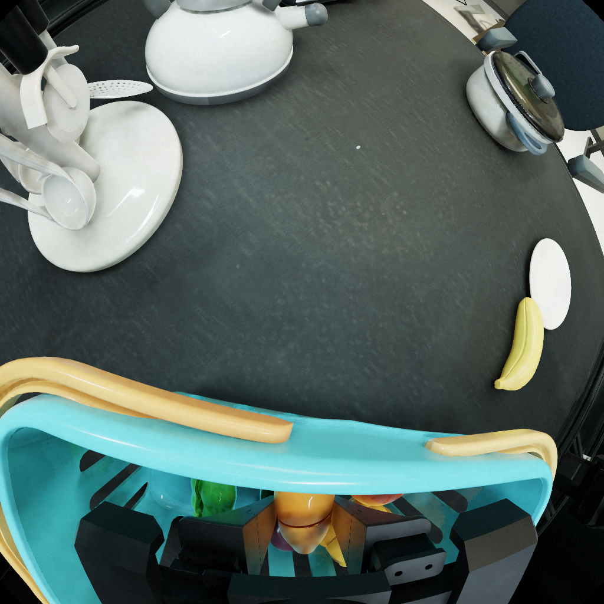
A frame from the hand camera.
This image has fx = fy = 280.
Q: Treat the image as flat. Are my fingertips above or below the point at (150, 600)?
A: above
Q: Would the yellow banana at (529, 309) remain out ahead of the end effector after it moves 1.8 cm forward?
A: yep
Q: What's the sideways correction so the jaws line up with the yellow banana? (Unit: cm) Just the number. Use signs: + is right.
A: 20.6
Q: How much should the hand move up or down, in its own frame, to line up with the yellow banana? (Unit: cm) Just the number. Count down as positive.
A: -12.4
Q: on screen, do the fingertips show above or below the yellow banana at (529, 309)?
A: below
